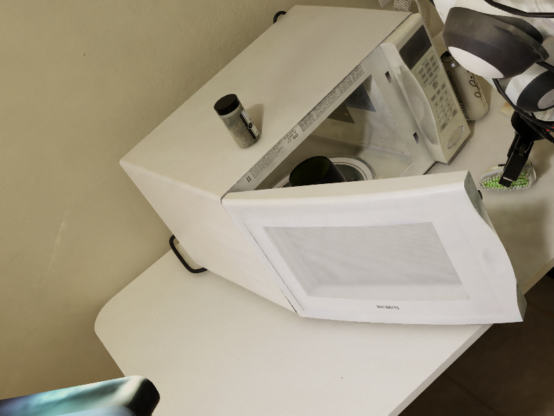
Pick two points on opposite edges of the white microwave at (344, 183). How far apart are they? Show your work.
True size ≈ 64.0 cm
Opposite edges: (169, 242), (465, 144)
Size in the image = √((465 - 169)² + (242 - 144)²) = 312 px
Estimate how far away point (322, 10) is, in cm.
168.9
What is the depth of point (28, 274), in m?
1.70
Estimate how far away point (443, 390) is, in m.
2.21
